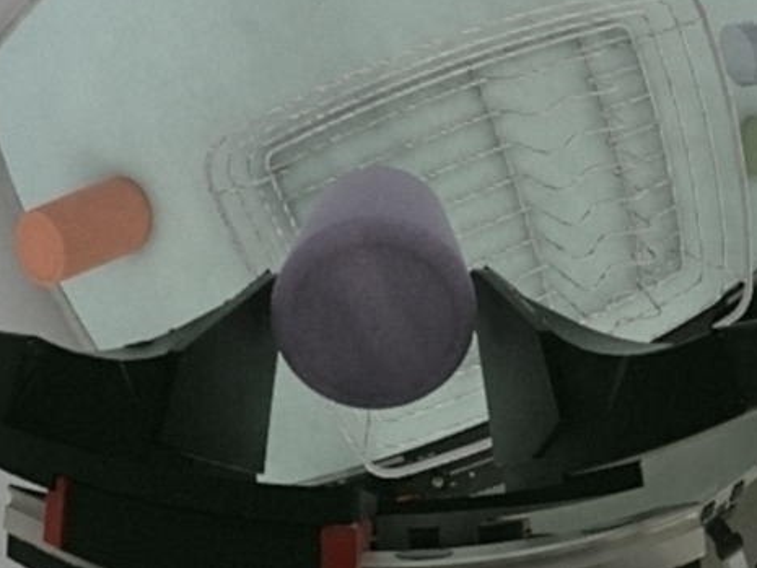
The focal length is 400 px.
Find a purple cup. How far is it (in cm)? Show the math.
Pixel: (378, 331)
Endpoints: (291, 247), (473, 338)
Span in pixels = √((473 − 291)² + (338 − 247)²) = 203 px
Actual span ≈ 5.8 cm
Distance from the camera = focal length × actual span / span in pixels = 400 × 5.8 / 203 = 11.4 cm
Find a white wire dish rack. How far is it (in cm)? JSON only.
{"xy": [207, 170], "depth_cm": 24.2}
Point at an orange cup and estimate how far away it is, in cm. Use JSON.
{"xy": [70, 231], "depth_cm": 25.2}
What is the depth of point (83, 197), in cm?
28.2
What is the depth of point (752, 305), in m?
0.378
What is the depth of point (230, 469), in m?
0.094
